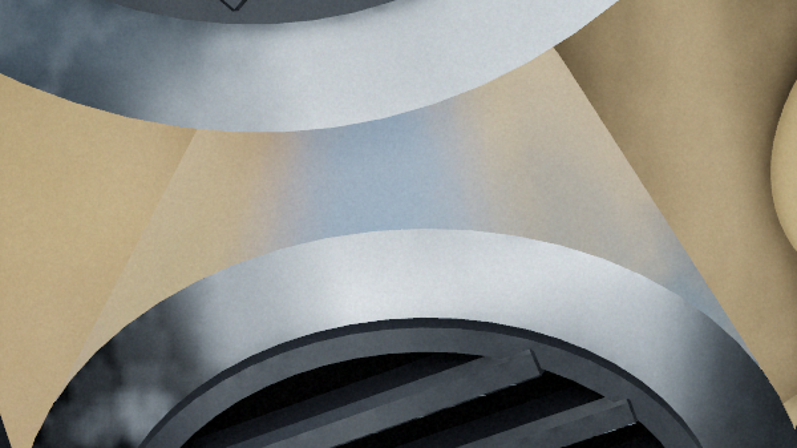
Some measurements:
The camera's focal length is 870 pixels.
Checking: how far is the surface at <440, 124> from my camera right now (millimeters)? Approx. 97 millimeters
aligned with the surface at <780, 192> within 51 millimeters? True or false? False
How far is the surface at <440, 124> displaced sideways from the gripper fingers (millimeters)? Right: 4 millimeters
